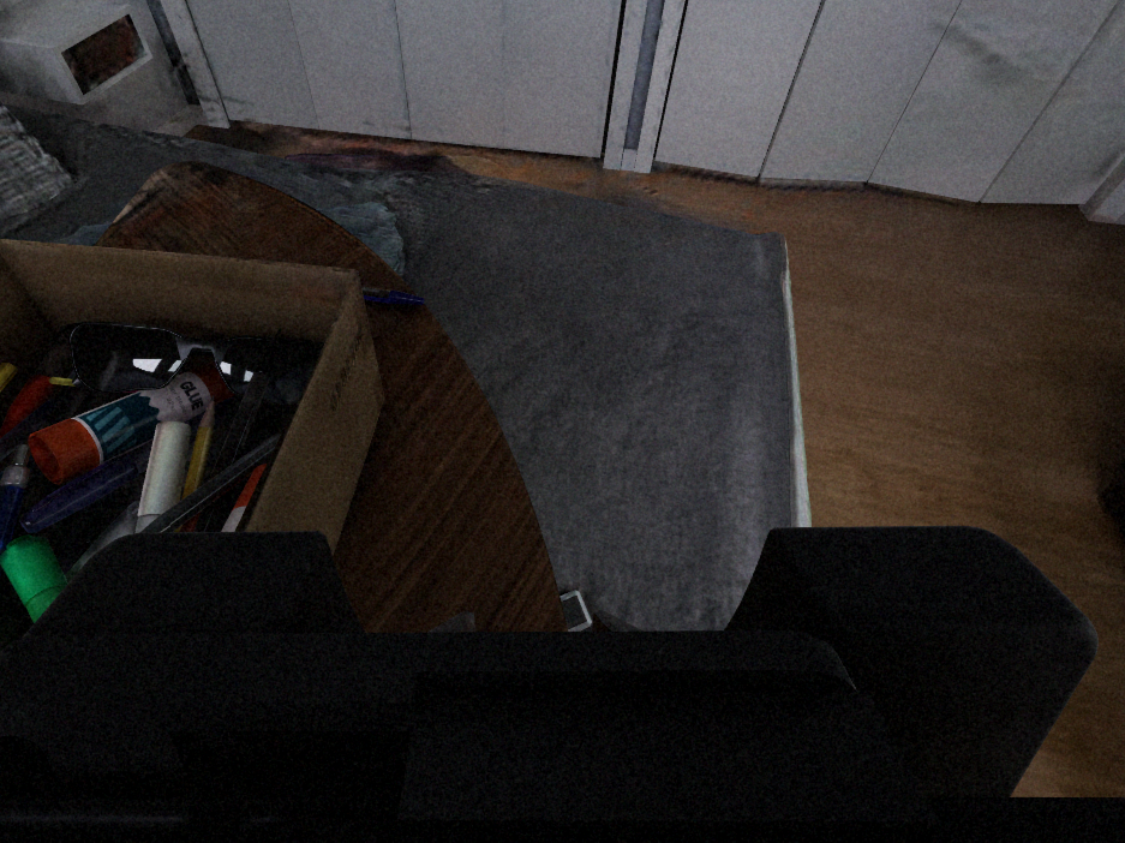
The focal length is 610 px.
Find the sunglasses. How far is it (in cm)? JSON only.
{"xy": [124, 358], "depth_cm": 31.6}
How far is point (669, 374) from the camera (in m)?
1.04
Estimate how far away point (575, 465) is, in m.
0.91
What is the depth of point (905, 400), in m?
1.59
